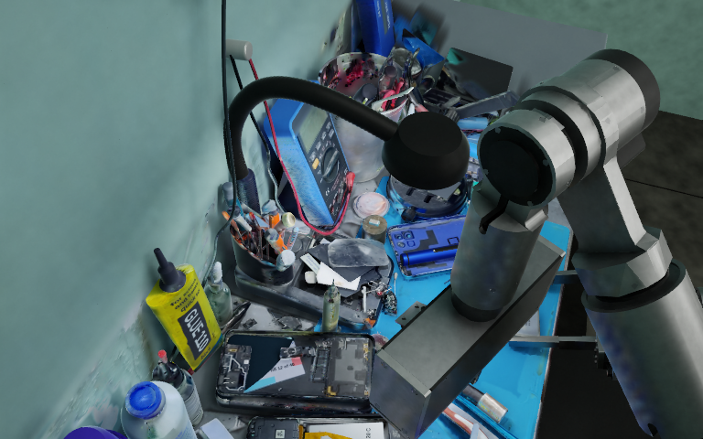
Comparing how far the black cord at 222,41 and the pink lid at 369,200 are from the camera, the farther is the pink lid.
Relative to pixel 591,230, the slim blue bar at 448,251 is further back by 44 cm.
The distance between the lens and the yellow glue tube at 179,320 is 63 cm.
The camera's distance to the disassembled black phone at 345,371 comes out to 70 cm.
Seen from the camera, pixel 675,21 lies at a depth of 199 cm.
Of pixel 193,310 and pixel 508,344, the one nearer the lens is pixel 193,310.
